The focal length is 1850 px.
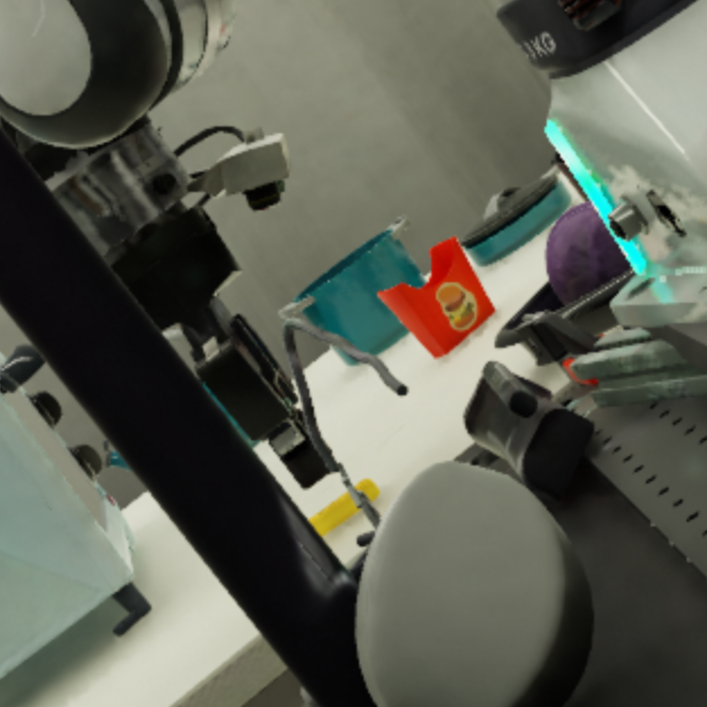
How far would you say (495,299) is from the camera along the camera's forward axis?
1509mm

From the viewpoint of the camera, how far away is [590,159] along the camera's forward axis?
0.770 meters

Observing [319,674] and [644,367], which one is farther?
[644,367]

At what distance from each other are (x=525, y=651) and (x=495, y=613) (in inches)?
0.57

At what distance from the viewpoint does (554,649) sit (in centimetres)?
57.0

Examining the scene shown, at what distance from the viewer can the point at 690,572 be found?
0.636m

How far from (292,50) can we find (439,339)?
80.9 centimetres

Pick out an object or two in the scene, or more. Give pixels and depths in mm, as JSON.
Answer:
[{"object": "light blue toaster oven", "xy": [23, 511], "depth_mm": 1247}, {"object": "red container", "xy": [430, 310], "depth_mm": 1411}]

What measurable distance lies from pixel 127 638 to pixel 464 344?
345mm

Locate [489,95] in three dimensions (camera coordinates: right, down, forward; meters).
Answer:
(0.165, -0.313, 2.243)

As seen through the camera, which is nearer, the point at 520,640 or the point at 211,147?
the point at 520,640

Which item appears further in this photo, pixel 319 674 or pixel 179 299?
pixel 179 299

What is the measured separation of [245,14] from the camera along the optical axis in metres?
2.122

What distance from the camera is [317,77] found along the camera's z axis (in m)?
2.140

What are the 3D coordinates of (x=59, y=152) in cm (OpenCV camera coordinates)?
(-16.6, -11.4, 104.9)

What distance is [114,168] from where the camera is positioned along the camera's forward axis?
1.051m

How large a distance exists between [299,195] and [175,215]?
1.072 m

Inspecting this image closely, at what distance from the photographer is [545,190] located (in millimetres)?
1676
